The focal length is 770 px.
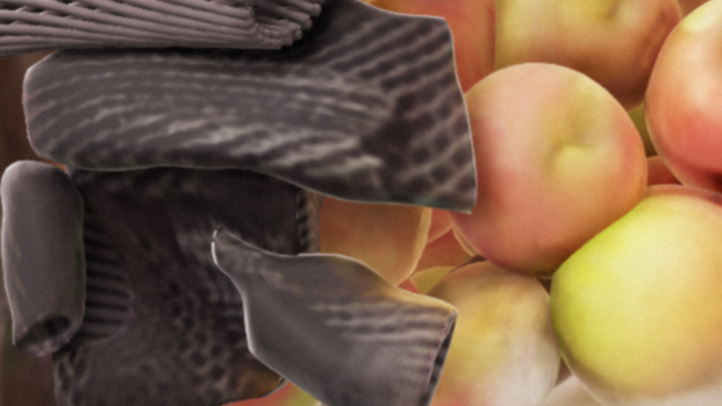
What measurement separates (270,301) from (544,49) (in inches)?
5.69

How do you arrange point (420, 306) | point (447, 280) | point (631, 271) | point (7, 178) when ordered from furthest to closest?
point (447, 280) > point (7, 178) > point (631, 271) > point (420, 306)

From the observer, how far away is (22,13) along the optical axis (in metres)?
0.264

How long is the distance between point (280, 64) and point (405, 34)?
4.6 centimetres

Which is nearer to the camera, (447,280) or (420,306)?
(420,306)

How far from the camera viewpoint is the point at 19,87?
0.322 m

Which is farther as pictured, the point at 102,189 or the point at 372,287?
the point at 102,189

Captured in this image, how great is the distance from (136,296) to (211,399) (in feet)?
0.171

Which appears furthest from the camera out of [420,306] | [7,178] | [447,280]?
[447,280]

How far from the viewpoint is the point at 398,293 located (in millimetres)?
248

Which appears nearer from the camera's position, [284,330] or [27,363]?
[284,330]

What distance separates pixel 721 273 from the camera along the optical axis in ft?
0.831

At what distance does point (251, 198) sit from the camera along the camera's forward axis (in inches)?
10.29

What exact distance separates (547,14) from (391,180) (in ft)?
0.340

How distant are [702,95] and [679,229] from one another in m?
0.055

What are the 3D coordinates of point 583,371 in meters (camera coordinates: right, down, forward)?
(0.079, 0.060, 0.277)

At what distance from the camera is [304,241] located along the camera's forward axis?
0.270 metres

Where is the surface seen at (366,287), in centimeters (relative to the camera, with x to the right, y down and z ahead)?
(0.2, 2.7, 24.9)

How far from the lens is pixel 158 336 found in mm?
301

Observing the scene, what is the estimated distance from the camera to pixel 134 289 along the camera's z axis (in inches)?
12.14

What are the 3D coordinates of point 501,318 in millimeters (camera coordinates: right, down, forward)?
(50, 41, 276)

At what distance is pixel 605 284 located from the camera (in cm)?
26.3

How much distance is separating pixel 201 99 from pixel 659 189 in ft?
0.554
